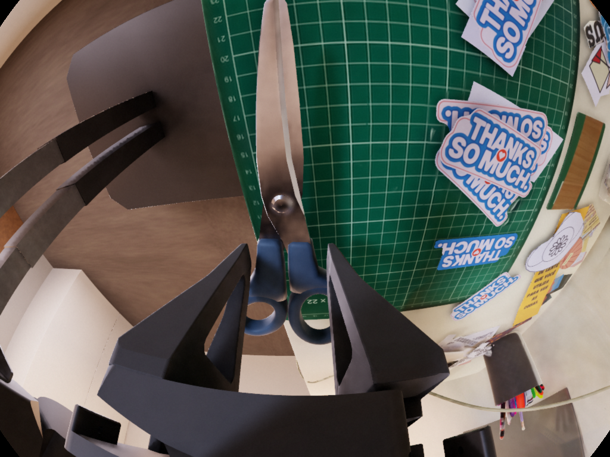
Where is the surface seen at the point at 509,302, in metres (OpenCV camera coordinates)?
(0.248, 0.090, 0.227)

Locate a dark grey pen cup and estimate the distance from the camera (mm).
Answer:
(503, 361), 265 mm

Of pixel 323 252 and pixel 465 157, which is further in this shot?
pixel 323 252

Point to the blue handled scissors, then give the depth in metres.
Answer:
[285, 128], 0.080 metres

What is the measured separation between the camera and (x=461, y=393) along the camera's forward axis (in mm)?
501

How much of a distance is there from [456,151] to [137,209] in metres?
1.335

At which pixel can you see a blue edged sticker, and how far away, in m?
(467, 247), 0.161 m

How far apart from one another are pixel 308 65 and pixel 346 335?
11.8cm

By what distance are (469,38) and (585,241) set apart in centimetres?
28.3

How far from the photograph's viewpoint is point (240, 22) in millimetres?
82

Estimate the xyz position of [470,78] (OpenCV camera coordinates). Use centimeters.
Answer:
(8.3, -7.5, 9.2)

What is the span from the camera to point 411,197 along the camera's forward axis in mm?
138

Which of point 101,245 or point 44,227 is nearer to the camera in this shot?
point 44,227

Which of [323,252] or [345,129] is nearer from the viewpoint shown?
[345,129]

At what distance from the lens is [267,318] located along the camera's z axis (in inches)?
6.16

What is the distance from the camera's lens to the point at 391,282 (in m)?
0.188

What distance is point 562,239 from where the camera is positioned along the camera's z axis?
15.6cm

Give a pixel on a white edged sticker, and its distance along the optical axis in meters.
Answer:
(461, 309), 0.218 meters

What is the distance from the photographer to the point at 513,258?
0.569 feet

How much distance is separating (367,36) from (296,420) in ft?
0.435

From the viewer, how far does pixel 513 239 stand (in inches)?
6.15
